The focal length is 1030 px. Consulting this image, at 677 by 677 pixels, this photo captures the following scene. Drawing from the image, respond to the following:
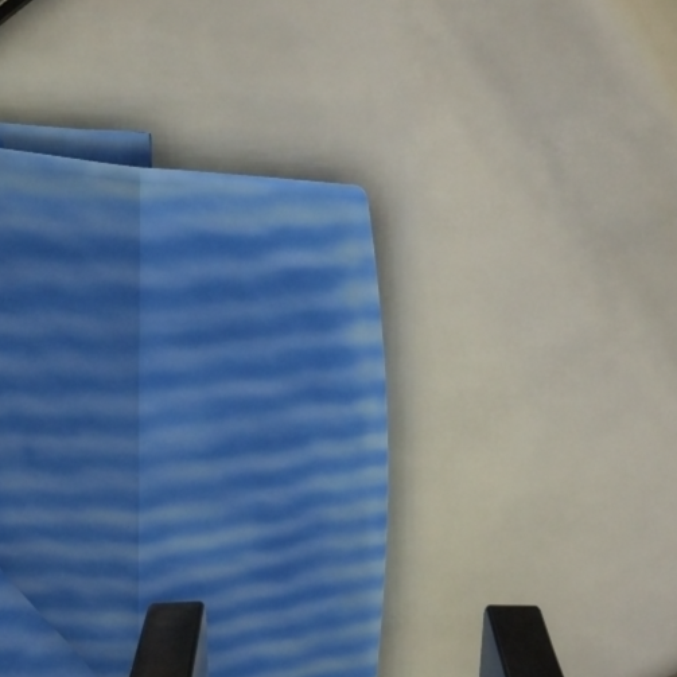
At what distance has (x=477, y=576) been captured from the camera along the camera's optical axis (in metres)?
0.199

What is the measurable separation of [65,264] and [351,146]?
2.00 inches

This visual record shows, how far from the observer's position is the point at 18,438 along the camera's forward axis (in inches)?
6.62

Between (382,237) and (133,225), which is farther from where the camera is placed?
(382,237)

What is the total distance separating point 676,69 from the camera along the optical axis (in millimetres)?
157

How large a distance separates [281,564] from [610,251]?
79mm

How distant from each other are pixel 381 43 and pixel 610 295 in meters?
0.058

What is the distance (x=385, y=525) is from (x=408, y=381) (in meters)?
0.027

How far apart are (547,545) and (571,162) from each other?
73mm

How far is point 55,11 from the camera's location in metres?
0.162

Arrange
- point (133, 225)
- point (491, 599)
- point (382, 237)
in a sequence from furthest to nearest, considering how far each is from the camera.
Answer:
point (491, 599)
point (382, 237)
point (133, 225)

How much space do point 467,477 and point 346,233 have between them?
5.4 centimetres

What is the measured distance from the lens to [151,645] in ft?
0.404

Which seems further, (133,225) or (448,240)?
(448,240)

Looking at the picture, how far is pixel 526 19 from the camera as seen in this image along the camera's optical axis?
159mm

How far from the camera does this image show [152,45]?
164 mm

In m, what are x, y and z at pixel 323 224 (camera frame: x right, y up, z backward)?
(-0.002, 0.018, -0.165)

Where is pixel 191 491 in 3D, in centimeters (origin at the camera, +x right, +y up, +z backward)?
(-2.5, -2.6, -17.2)

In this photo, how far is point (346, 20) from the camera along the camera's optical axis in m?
0.164

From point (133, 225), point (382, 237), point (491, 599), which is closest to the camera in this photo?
point (133, 225)

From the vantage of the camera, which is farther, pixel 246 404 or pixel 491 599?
pixel 491 599

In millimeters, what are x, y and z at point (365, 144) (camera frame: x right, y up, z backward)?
(4, 32, -171)

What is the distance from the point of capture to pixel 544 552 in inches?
7.77
